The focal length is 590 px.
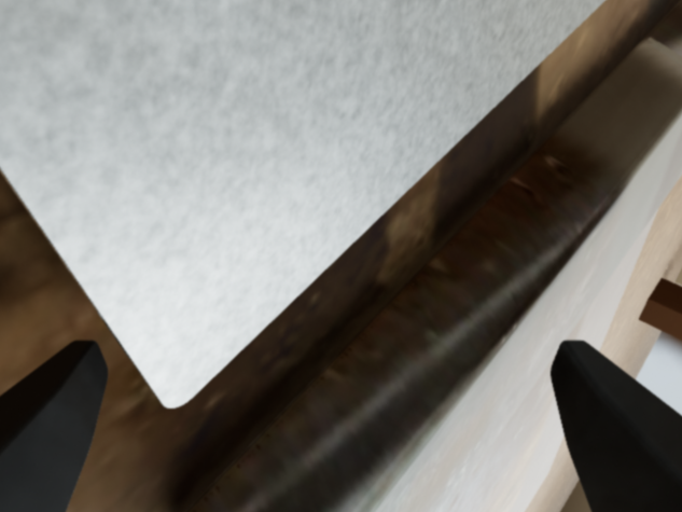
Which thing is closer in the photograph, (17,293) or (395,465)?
(17,293)

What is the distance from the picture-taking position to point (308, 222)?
0.433 feet

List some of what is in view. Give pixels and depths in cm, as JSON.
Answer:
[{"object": "grey rectangular block", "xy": [555, 250], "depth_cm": 26.3}]

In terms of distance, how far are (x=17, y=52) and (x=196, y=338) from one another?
65 millimetres

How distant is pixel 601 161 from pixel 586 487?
235mm

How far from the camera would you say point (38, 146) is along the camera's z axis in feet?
0.25

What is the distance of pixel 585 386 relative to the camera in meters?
0.10

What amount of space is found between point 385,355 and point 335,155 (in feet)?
0.40

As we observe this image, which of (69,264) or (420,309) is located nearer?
(69,264)

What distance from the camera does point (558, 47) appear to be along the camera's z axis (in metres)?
0.28

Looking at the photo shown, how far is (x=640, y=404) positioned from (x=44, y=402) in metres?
0.09

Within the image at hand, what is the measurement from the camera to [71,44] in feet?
0.24

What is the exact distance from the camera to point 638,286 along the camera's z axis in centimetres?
115.9

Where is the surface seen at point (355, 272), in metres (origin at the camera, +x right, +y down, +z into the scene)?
(0.005, 0.006, 0.220)

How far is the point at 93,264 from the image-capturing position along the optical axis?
91mm

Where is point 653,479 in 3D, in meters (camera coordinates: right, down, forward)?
(0.043, 0.031, 0.083)

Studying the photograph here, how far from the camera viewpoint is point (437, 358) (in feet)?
0.75

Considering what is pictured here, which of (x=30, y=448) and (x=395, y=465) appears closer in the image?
(x=30, y=448)
